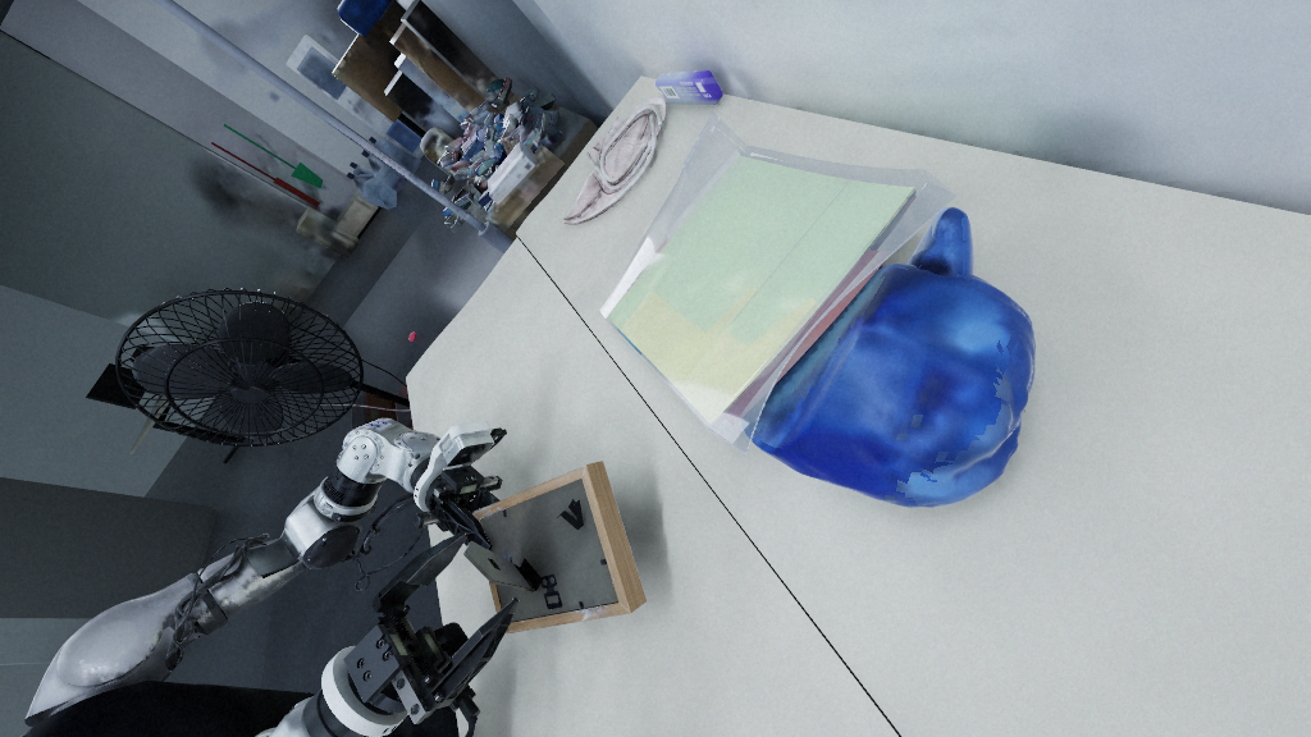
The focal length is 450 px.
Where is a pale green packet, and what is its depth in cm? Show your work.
Pixel: (762, 261)
Edges: (655, 373), (828, 161)
Apparent span = √((828 − 655)² + (373 − 161)²) = 274 px
True span ≈ 28.0 cm
Distance = focal length × true span / apparent span = 450 × 28.0 / 274 = 46.0 cm
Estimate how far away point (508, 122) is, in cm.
164.0
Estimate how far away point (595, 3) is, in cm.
80.0
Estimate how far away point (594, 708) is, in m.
0.420
